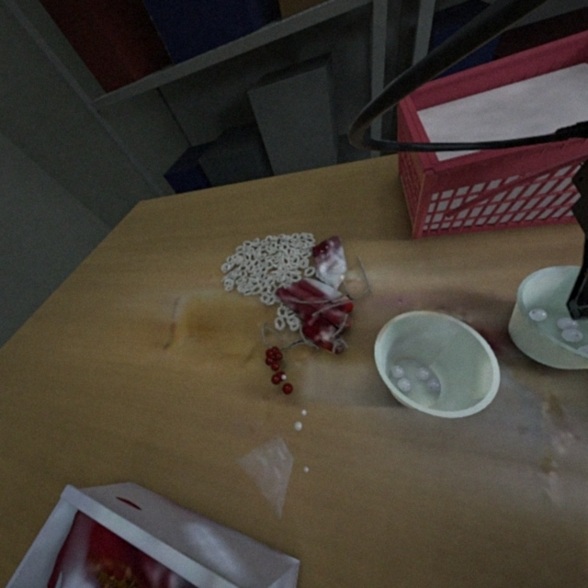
Input: If I'm looking through this camera, how far away is the translucent plastic bag at (276, 461)? Measure in centimetres.
Output: 19.3
Input: Camera distance of the white chain links at (256, 253)? Measure in centimetres.
Output: 37.2
Input: From the white chain links at (256, 253), how far is the tub at (469, 369)? Measure in centimetres.
Output: 31.4
Input: Nearer to camera: the tub at (469, 369), or the spot at (19, 506)?
Output: tub at (469, 369)
Input: Which one's nearer, the spot at (96, 373) or the spot at (326, 576)?
Output: spot at (326, 576)
Input: Identify whichever of the spot at (440, 302) and the spot at (339, 68) lies farther from the camera.
Output: spot at (339, 68)
Input: What's the depth to the red beads at (270, 362)? Measure in centimetres.
Output: 23.5
